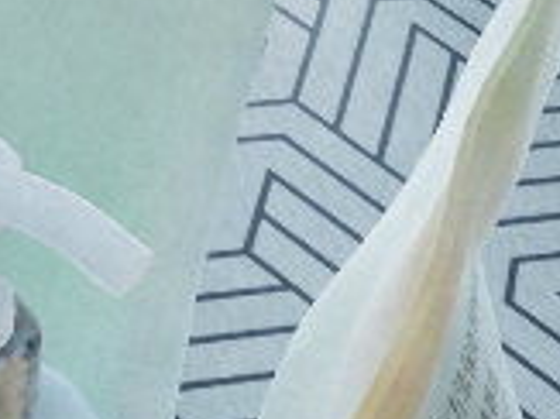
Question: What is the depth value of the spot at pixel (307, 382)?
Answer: 0.279 m

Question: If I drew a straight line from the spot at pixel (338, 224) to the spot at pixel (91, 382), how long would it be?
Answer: 0.124 m

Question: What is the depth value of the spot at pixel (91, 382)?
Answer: 0.432 m

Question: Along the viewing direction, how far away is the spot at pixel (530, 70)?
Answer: 0.245 m

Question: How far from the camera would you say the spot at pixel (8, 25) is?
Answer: 0.390 m

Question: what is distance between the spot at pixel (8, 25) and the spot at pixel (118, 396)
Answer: 0.084 m

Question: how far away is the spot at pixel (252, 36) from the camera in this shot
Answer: 0.396 m

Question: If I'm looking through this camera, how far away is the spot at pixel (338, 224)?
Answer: 0.541 m

